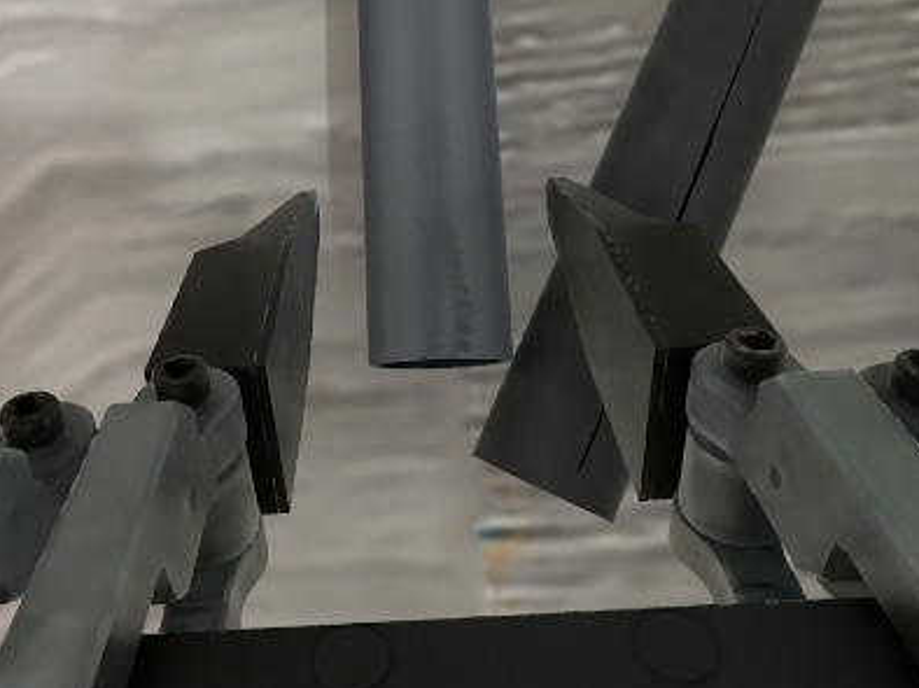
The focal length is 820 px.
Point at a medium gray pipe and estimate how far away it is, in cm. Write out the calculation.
Location: (416, 152)
Edges: (359, 67), (494, 63)
Size in the image = sqrt((494 - 359)^2 + (67 - 63)^2) = 135 px
Physical size: about 2.7 cm
Depth = focal length * physical size / size in the image = 820 * 2.7 / 135 = 16.4 cm
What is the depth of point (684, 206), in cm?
14.8
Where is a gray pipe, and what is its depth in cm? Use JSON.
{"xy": [707, 38], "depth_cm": 15.6}
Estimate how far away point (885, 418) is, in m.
0.057
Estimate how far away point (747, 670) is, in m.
0.048
